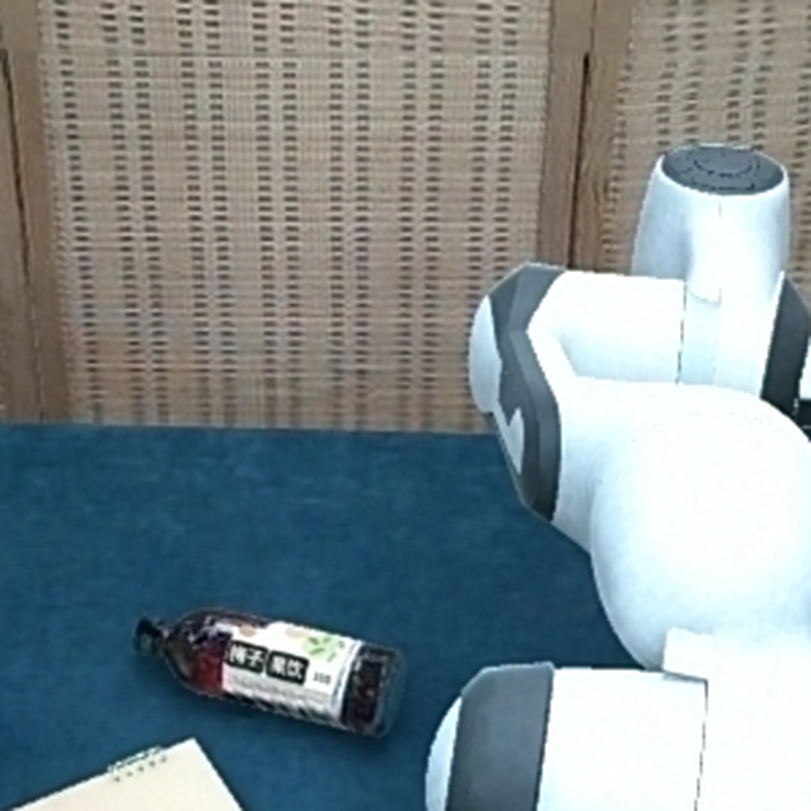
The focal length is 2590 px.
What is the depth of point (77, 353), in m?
2.457
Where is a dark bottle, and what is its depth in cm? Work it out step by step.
Location: (345, 701)
Edge pixels: (154, 637), (400, 696)
Apparent size = √((400 - 154)² + (696 - 637)²) = 253 px
Real size ≈ 19.1 cm
Distance from the camera = focal length · real size / apparent size = 2590 · 19.1 / 253 = 195.5 cm
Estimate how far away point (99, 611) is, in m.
2.018
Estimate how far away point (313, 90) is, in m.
2.222
